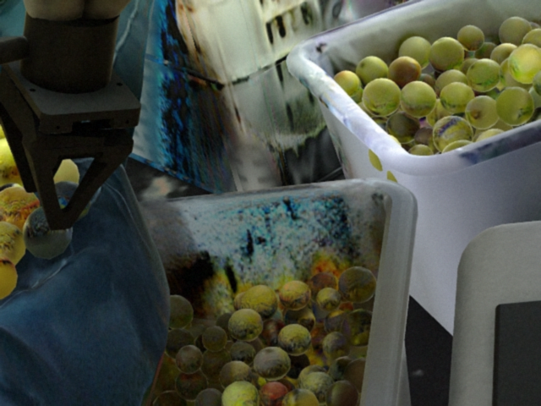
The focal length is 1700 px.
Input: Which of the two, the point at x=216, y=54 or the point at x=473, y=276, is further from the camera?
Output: It would be the point at x=216, y=54.
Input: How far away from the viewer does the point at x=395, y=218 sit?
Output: Its depth is about 4.3 feet.
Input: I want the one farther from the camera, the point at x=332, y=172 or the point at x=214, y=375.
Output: The point at x=332, y=172 is deeper.
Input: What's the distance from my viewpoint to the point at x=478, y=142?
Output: Looks like 4.5 feet.
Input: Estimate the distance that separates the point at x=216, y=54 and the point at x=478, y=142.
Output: They're about 1.3 feet apart.
